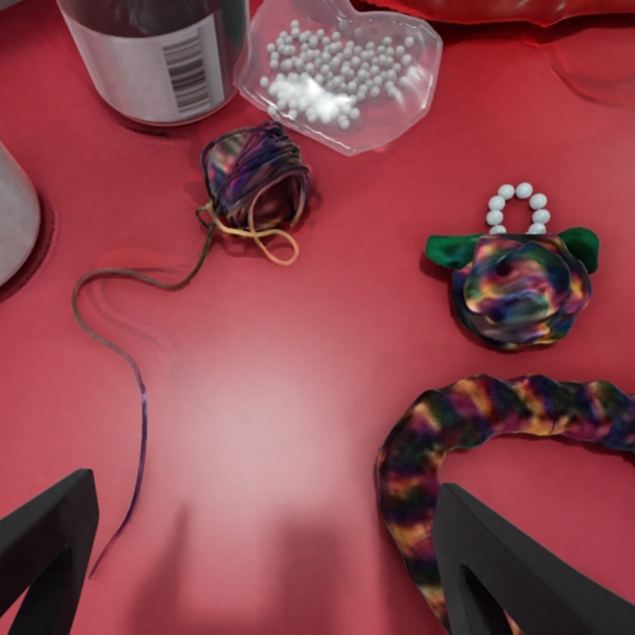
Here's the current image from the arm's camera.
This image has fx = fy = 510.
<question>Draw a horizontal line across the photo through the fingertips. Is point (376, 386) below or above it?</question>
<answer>Point (376, 386) appears above the fingertips in the photo.</answer>
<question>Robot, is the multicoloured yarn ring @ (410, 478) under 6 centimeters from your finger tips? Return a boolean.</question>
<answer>false</answer>
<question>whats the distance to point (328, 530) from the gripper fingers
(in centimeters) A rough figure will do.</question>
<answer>Roughly 11 centimeters.</answer>
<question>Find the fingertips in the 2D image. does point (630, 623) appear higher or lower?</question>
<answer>In the 2D image, point (630, 623) appears lower than the fingertips.</answer>
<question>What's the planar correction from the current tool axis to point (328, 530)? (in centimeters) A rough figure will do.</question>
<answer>In the tool frame, pointing the fingers straight at point (328, 530) calls for a shift of 3 centimeters to the right and 8 centimeters down.</answer>
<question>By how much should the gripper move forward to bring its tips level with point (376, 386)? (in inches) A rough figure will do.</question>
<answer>Around 4 inches to go.</answer>
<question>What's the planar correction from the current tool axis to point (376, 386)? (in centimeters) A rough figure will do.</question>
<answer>Aligning the claw with point (376, 386) in the tool frame takes 5 centimeters to the right and 4 centimeters down.</answer>
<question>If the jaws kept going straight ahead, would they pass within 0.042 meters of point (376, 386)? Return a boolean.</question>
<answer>false</answer>
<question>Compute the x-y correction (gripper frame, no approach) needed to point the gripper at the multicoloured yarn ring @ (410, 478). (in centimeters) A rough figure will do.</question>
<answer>It's 5 centimeters to the right and 5 centimeters down.</answer>
